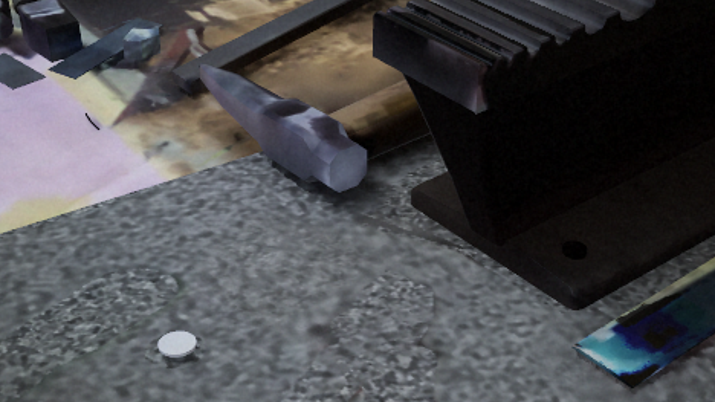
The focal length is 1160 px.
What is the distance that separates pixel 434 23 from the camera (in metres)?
0.43

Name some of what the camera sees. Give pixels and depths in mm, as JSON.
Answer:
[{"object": "flat dark grey square", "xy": [16, 75], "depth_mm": 714}, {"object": "grooved dark anvil", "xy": [624, 141], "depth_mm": 519}, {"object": "small white disc", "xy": [170, 347], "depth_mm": 449}, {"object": "large hammer", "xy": [353, 133], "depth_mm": 549}]

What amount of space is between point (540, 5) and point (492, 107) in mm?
49

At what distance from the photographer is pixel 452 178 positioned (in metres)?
0.49

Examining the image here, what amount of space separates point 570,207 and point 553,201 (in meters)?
0.01

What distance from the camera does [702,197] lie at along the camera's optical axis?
53.0 centimetres

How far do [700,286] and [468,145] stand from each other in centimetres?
11.5

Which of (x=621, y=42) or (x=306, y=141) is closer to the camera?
(x=621, y=42)

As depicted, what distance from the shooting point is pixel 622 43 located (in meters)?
0.45

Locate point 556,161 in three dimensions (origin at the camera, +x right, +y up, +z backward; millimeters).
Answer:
(84, 17, -490)

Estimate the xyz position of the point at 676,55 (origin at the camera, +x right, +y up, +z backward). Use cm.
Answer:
(13.6, 6.2, -50.0)

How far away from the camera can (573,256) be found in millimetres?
488

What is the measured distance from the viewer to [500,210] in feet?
1.58

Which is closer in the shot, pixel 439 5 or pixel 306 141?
pixel 439 5

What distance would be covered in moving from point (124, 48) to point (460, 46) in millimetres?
356

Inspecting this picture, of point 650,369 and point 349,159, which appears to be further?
point 349,159

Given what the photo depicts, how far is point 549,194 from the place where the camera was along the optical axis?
501 mm

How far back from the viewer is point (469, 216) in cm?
50.3
